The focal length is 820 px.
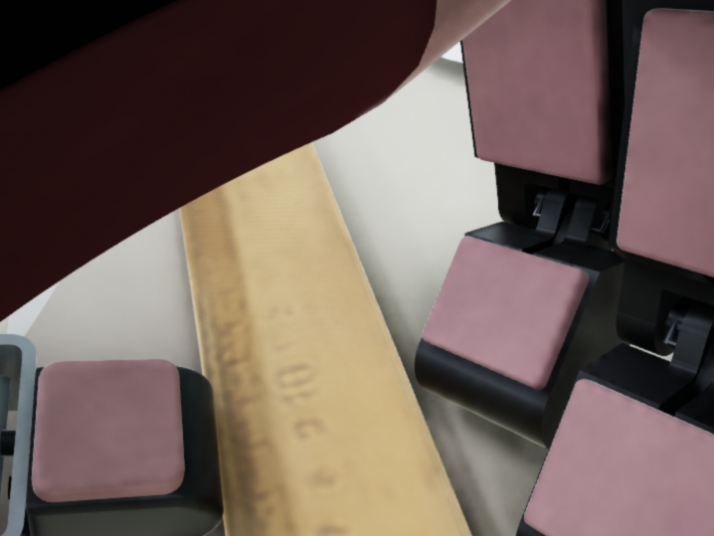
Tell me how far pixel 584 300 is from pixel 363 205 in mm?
82

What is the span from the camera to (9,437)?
0.385 ft

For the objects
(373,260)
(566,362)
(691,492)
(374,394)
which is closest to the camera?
(691,492)

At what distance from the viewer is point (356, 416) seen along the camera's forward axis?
13.7 cm

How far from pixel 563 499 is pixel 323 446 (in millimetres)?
43

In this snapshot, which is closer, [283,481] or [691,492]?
[691,492]

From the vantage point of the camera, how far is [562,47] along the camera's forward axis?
110 millimetres

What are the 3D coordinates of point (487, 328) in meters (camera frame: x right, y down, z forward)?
(0.020, 0.009, 0.126)

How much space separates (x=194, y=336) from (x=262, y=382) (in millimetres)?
27

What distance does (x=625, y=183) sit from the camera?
100mm

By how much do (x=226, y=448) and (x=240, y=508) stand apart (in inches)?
0.47

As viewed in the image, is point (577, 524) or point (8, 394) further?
point (8, 394)

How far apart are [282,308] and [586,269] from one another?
0.062 m

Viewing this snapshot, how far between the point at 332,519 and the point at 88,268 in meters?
0.093

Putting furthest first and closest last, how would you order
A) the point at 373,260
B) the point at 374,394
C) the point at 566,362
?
the point at 373,260 → the point at 374,394 → the point at 566,362

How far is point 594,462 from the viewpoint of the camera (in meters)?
0.102

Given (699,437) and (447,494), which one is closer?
(699,437)

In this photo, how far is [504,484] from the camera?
0.430ft

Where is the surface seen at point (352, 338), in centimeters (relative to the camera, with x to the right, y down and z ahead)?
(-0.1, 1.3, 15.0)

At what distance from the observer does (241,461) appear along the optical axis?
0.132 meters

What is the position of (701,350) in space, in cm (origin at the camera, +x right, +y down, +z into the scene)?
(4.4, 1.1, 10.5)

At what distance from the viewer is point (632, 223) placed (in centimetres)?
10.0

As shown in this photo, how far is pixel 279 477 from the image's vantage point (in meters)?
0.129
